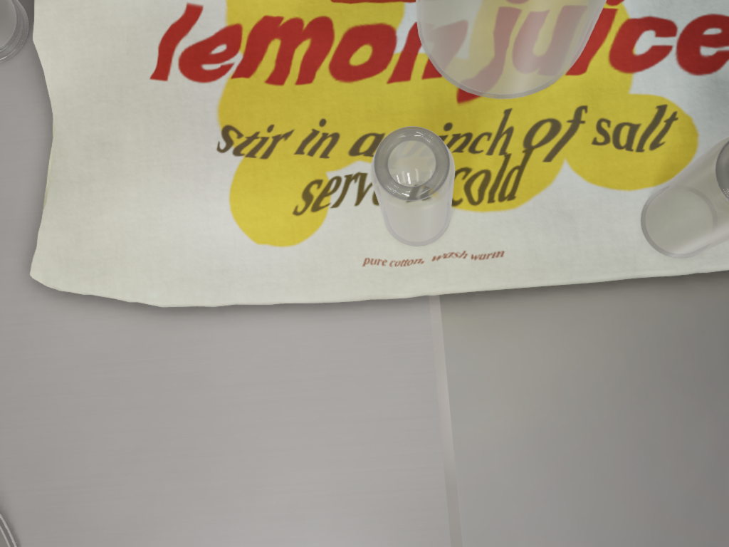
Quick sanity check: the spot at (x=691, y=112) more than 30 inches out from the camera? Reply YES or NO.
NO
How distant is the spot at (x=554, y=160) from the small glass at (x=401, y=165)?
5.9 inches
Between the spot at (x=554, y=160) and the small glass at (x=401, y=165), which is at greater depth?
the spot at (x=554, y=160)
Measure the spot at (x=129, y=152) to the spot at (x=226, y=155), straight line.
2.5 inches
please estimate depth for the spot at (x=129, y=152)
19.0 inches
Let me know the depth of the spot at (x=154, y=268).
18.5 inches
